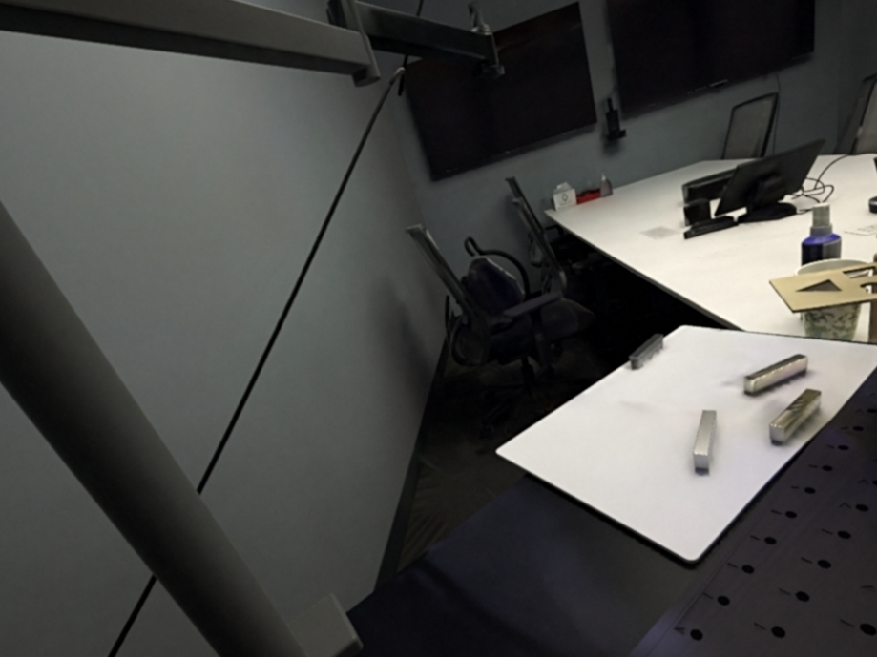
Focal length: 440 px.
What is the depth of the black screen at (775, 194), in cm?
130.6
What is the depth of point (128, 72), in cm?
85.7
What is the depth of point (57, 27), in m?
0.19
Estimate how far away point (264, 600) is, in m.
0.24
